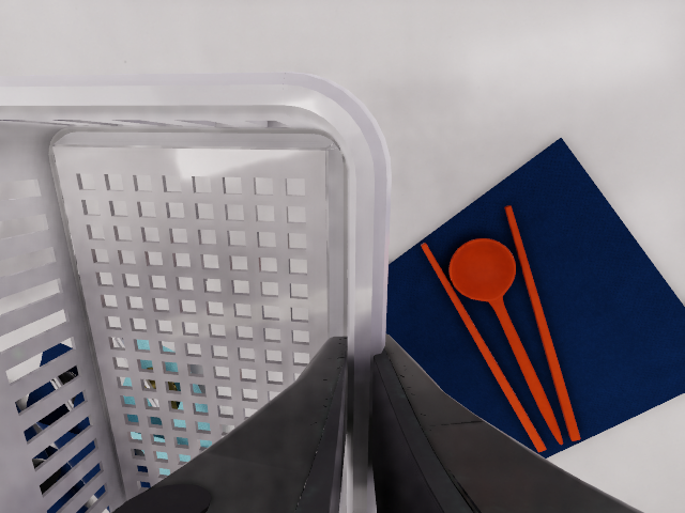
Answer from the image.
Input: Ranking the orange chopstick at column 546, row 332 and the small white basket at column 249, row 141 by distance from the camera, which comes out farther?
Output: the orange chopstick
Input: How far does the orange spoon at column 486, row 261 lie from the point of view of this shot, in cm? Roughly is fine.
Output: roughly 29 cm
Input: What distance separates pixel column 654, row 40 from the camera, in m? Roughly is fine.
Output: roughly 0.24 m
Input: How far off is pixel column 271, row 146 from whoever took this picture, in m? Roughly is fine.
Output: roughly 0.11 m
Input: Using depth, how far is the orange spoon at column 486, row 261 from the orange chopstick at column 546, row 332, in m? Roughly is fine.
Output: roughly 0.07 m
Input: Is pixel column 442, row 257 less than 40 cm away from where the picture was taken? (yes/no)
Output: yes
